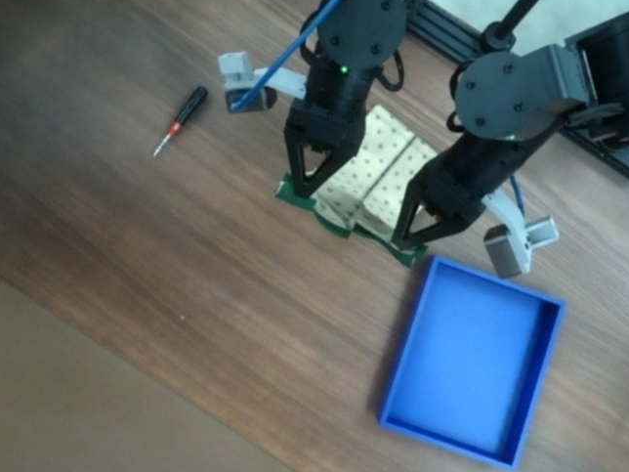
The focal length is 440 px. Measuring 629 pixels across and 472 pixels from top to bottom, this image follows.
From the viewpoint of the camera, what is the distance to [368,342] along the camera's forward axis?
743 mm

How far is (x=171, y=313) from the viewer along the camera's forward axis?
737 millimetres

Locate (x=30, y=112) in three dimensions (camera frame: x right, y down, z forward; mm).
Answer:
(-478, -208, 746)

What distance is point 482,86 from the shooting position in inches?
11.52

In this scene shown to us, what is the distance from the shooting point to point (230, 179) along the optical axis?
2.459ft

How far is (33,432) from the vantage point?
0.458 meters

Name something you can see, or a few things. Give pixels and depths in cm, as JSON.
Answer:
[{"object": "box", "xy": [452, 378], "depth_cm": 73.9}]

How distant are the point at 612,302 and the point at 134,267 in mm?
824

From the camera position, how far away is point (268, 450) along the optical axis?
0.731 metres

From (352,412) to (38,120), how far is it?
28.32 inches

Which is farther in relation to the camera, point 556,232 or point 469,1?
point 469,1

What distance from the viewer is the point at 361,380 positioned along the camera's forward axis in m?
0.740

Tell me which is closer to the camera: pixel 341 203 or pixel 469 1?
pixel 341 203

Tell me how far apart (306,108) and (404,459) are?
0.628 metres

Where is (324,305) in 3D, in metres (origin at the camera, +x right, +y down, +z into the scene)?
(0.018, 0.117, 0.744)

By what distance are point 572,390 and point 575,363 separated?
0.046 m

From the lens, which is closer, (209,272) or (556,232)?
(556,232)

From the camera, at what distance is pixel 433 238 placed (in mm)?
423
